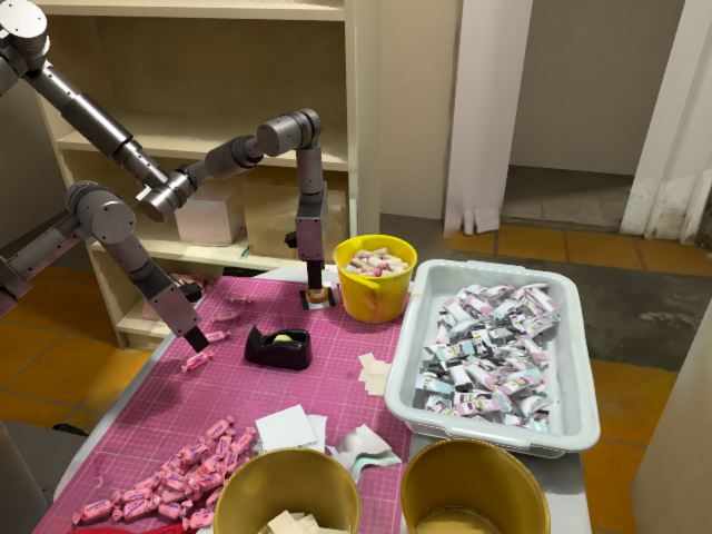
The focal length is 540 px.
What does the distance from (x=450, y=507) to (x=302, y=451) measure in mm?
216

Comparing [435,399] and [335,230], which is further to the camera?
[335,230]

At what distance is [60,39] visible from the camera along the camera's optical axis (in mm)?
1584

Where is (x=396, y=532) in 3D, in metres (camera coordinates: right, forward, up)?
(0.051, 0.680, -0.335)

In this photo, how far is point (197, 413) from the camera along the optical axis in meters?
0.848

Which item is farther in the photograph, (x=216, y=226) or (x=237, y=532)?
(x=216, y=226)

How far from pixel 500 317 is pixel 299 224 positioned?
384mm

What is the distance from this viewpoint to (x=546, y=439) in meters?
0.710

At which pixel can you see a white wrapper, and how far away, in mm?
(288, 433), 715 mm

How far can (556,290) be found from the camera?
1020 millimetres

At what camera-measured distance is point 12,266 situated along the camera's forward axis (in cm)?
62.9

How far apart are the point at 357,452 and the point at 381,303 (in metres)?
0.304

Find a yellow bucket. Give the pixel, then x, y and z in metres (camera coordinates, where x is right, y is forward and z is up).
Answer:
(383,302), at (0.050, 0.989, -0.064)

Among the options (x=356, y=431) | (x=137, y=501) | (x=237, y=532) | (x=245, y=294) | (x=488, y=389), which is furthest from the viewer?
(x=245, y=294)

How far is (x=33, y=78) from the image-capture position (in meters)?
0.997

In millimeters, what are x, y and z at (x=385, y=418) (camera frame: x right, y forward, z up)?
(46, 833, -234)

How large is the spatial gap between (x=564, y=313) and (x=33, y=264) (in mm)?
823

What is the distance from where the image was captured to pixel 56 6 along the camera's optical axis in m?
1.379

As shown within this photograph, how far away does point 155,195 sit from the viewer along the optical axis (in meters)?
1.051
